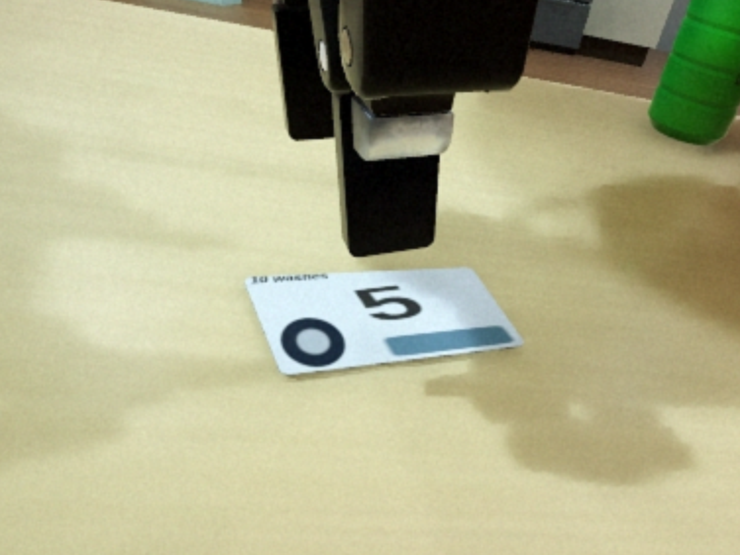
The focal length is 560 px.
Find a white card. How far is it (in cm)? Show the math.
Location: (307, 318)
Endpoints: (261, 327), (502, 311)
Size in the image = √((502 - 261)² + (327 - 311)²) = 242 px
Actual size ≈ 8.3 cm
Depth = focal length · actual size / size in the image = 560 · 8.3 / 242 = 19.2 cm
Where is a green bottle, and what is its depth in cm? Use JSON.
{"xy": [723, 79], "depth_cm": 38.7}
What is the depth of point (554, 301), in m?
0.222
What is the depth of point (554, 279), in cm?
23.5
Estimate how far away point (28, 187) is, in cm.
21.4
